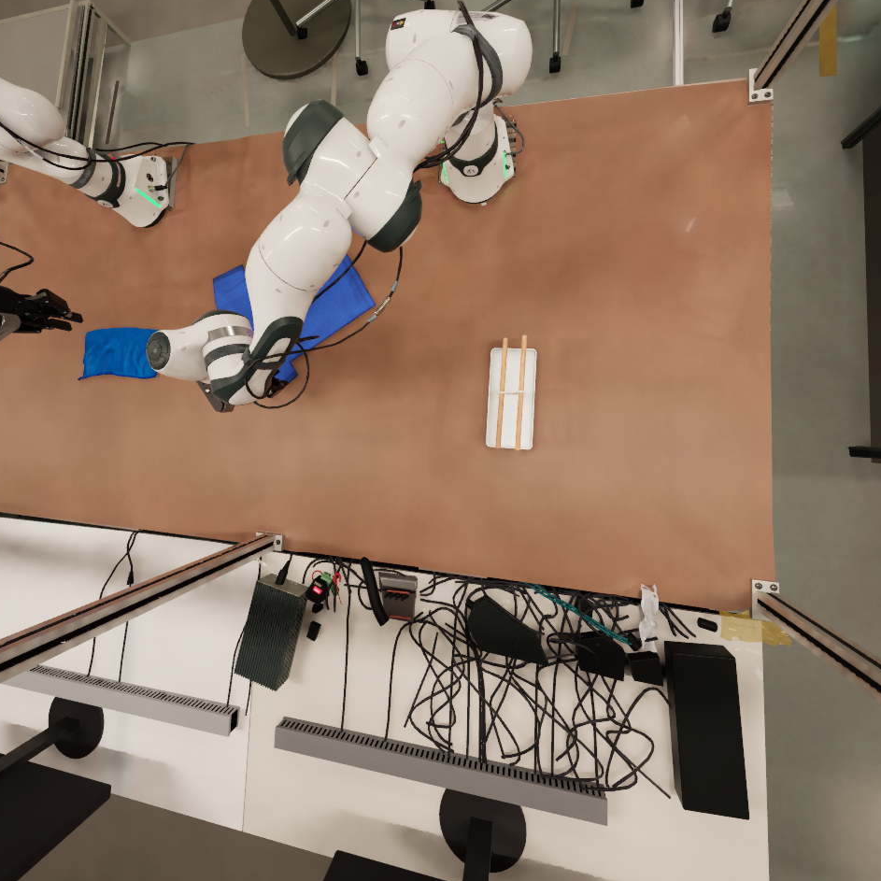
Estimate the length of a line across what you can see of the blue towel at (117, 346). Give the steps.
Physical span ≈ 15.4 cm
Opposite edges: (117, 327), (118, 376)
Apparent span = √((118 - 117)² + (376 - 327)²) = 49 px
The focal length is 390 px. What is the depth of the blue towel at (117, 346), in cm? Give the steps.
Distance = focal length · physical span / apparent span = 390 · 15.4 / 49 = 122.6 cm
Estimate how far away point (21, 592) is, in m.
1.232
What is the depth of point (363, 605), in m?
0.982
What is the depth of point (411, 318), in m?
1.019
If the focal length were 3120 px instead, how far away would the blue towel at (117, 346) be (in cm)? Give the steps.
Distance = focal length · physical span / apparent span = 3120 · 15.4 / 49 = 980.6 cm
